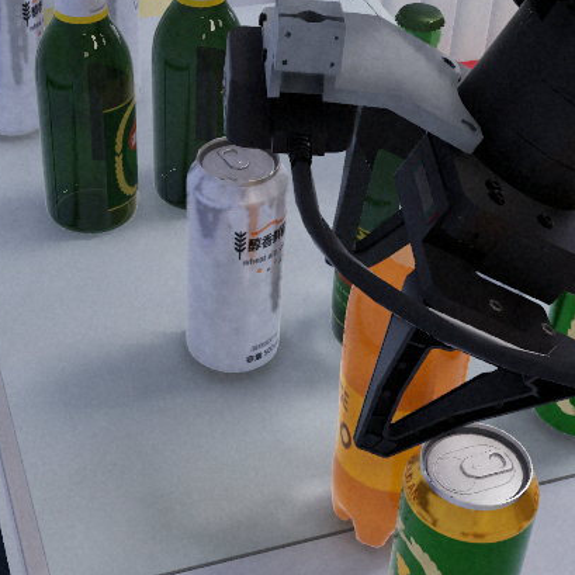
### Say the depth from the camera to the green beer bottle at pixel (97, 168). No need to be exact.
96 cm.

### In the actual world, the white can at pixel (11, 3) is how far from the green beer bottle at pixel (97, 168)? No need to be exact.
17 cm.

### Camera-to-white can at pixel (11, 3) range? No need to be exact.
102 cm.

